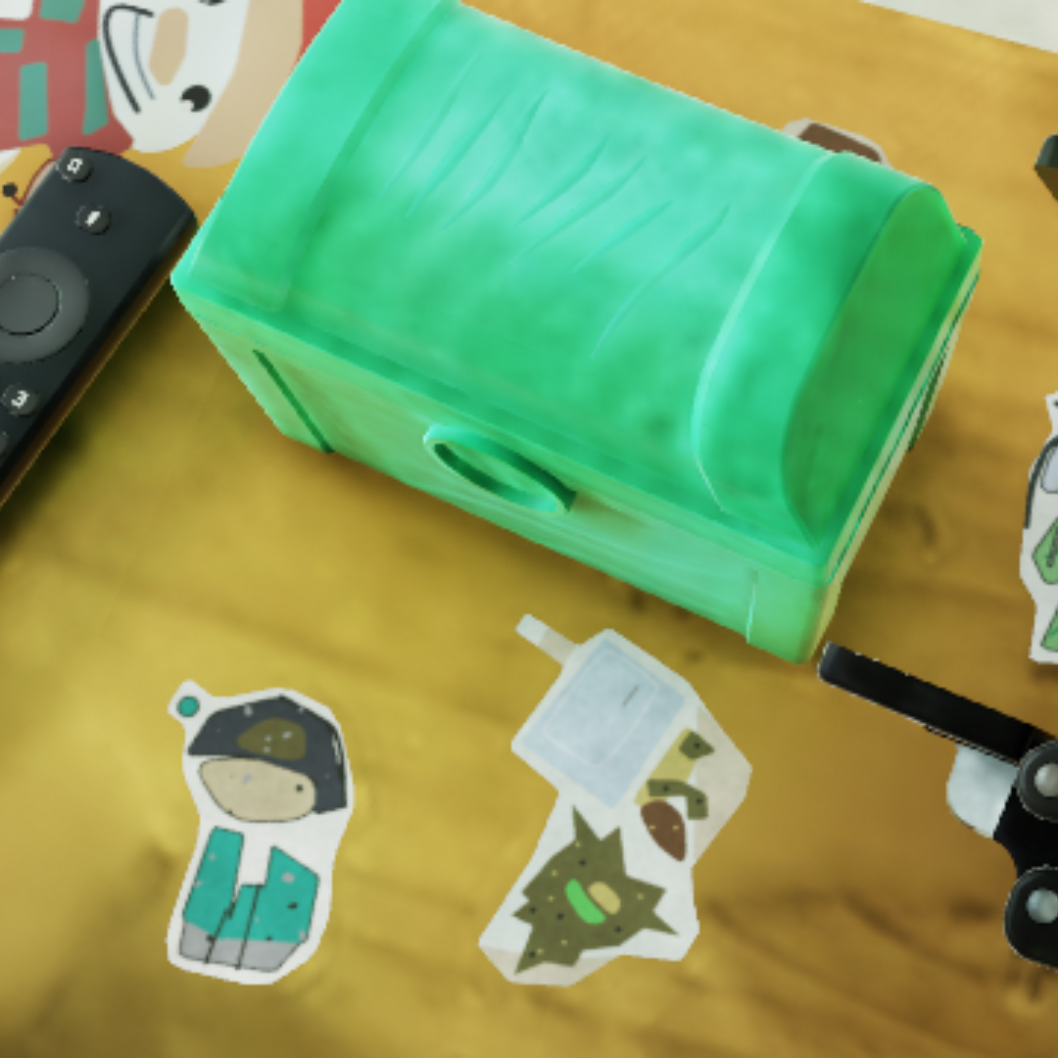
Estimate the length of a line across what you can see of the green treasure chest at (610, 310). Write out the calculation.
True span ≈ 13.3 cm
Edges: (246, 147), (913, 446)
Span in the image = sqrt((913 - 246)^2 + (446 - 147)^2) = 731 px
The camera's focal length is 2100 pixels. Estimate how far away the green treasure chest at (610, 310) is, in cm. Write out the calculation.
Depth = focal length * true span / span in the image = 2100 * 13.3 / 731 = 38.2 cm
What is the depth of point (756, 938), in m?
0.424
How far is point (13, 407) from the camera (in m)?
0.451
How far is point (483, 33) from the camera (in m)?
0.390
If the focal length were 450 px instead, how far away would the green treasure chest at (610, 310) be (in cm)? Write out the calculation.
Depth = focal length * true span / span in the image = 450 * 13.3 / 731 = 8.2 cm
